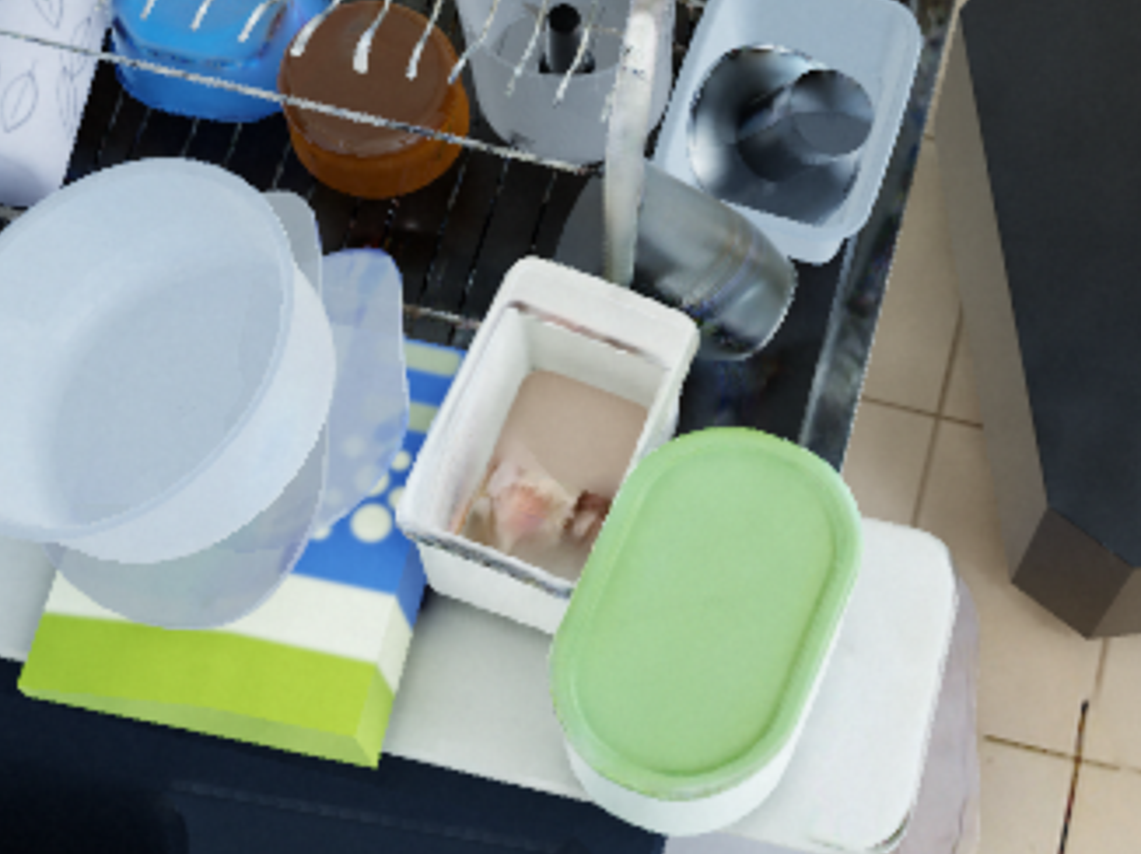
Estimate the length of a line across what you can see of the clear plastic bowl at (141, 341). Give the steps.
Real span ≈ 18.3 cm
Opposite edges: (87, 552), (185, 159)
Span in the image = sqrt((185 - 87)^2 + (552 - 159)^2) = 405 px
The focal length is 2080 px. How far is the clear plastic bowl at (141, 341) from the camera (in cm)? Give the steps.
Distance from the camera = focal length * real span / span in the image = 2080 * 18.3 / 405 = 94.0 cm
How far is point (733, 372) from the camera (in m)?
1.11
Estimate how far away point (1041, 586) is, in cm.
186.8
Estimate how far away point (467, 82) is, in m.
1.16
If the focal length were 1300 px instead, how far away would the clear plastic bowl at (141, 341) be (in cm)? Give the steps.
Distance from the camera = focal length * real span / span in the image = 1300 * 18.3 / 405 = 58.7 cm
